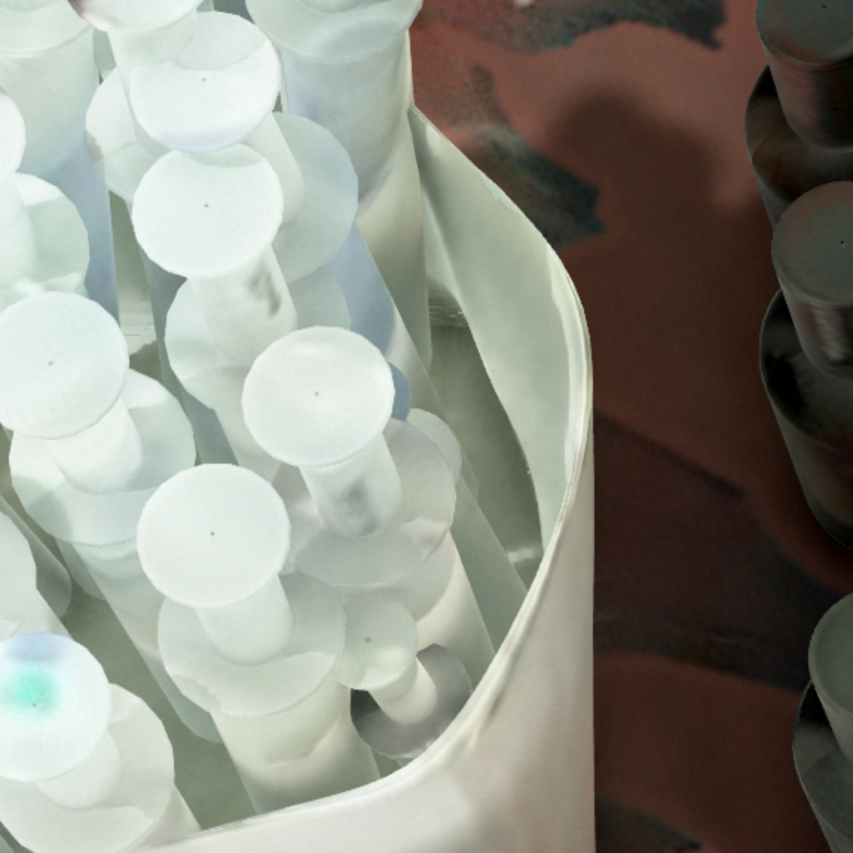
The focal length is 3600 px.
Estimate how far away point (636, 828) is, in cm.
58.8
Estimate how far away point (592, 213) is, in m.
0.64
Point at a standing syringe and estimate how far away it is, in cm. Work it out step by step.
Position in the image: (223, 587)
Edge pixels: (162, 658), (343, 609)
Size in the image = √((343 - 162)² + (658 - 609)²) = 188 px
Actual size ≈ 2.5 cm
Distance from the camera = focal length × actual size / size in the image = 3600 × 2.5 / 188 = 47.9 cm
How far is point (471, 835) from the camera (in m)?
0.50
